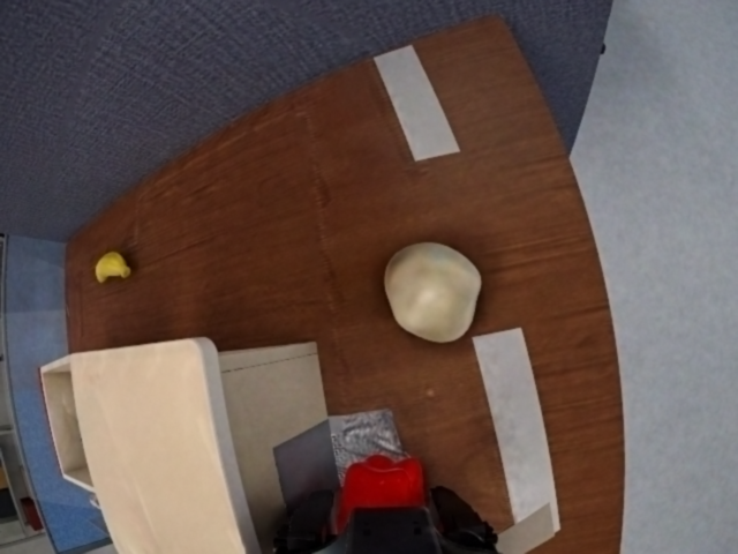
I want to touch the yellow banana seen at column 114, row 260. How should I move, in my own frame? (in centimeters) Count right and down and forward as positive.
[-26.0, -15.3, +11.0]
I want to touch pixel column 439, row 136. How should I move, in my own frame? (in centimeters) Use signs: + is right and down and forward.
[+3.5, -21.0, +1.0]
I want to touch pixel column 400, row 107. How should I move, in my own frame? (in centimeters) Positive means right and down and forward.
[+1.3, -23.5, +1.8]
